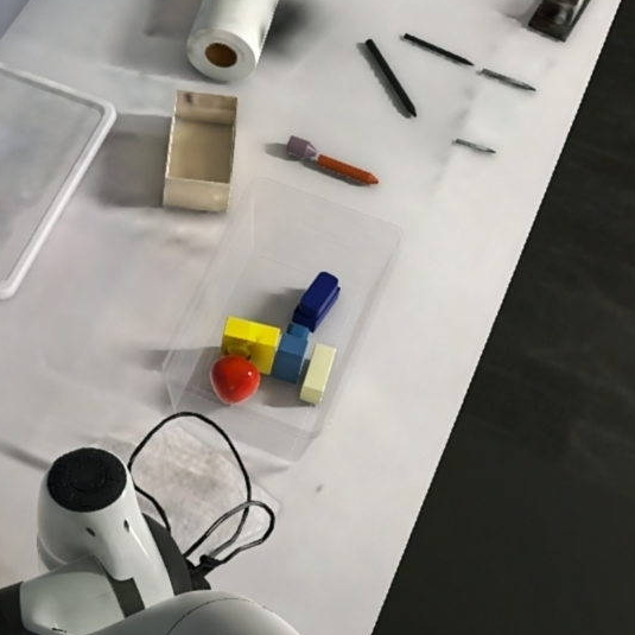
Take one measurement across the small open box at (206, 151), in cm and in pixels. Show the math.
Real span ≈ 8.6 cm
Endpoints: (168, 147), (233, 154)
Apparent span = √((233 - 168)² + (154 - 147)²) = 65 px
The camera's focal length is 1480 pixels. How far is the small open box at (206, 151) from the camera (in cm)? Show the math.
Depth = focal length · real span / apparent span = 1480 · 8.6 / 65 = 195.8 cm
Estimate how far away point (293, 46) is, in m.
2.073
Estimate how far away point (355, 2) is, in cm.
213.2
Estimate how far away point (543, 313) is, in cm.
314.9
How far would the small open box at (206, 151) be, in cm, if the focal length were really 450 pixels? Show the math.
Depth = focal length · real span / apparent span = 450 · 8.6 / 65 = 59.5 cm
